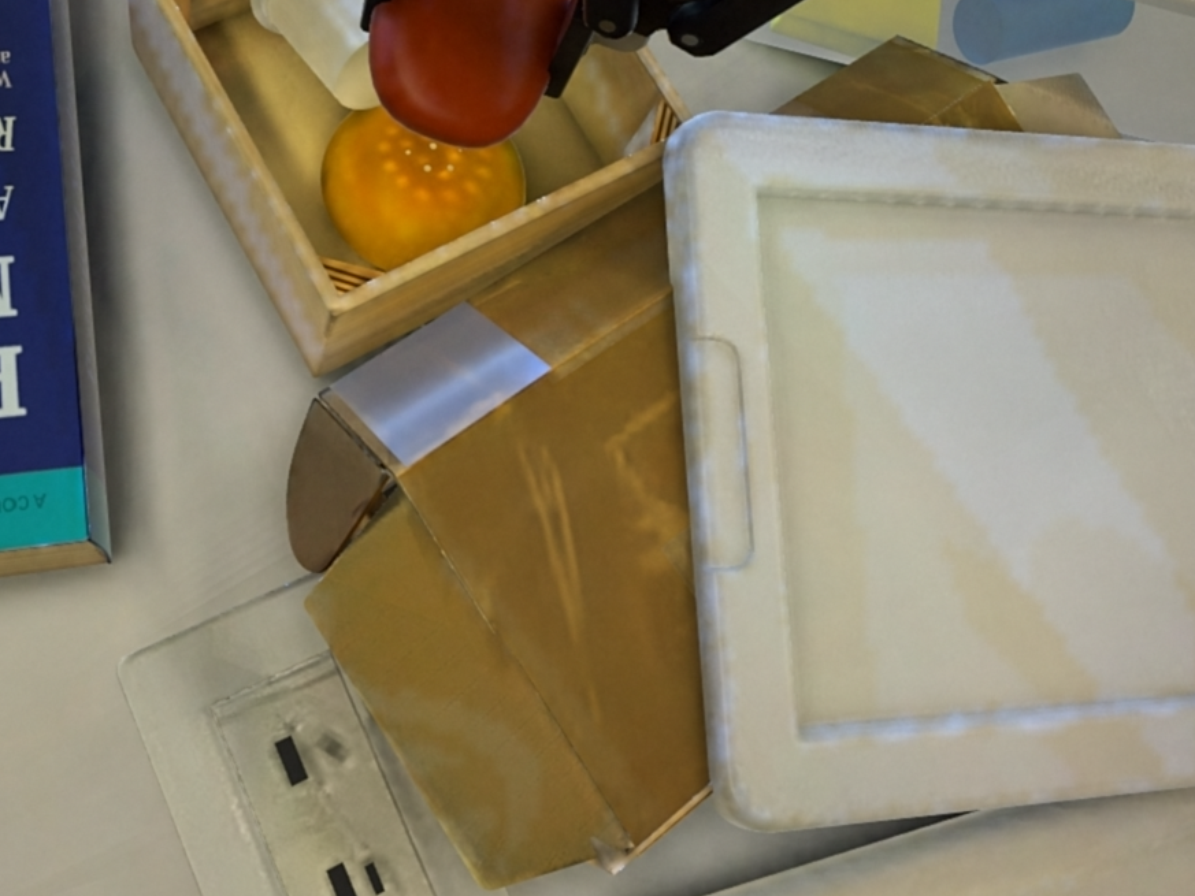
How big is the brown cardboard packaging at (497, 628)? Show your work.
Physical size ≈ 16.1 cm
Edges: (471, 296), (517, 882)
Size in the image = √((517 - 471)² + (882 - 296)²) = 588 px
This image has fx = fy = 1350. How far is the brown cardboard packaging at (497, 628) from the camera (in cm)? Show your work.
Depth = focal length × physical size / size in the image = 1350 × 16.1 / 588 = 37.0 cm
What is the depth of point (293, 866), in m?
0.38
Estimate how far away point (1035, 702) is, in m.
0.40
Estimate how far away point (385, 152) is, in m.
0.44
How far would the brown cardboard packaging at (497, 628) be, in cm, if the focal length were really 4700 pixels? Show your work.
Depth = focal length × physical size / size in the image = 4700 × 16.1 / 588 = 128.7 cm
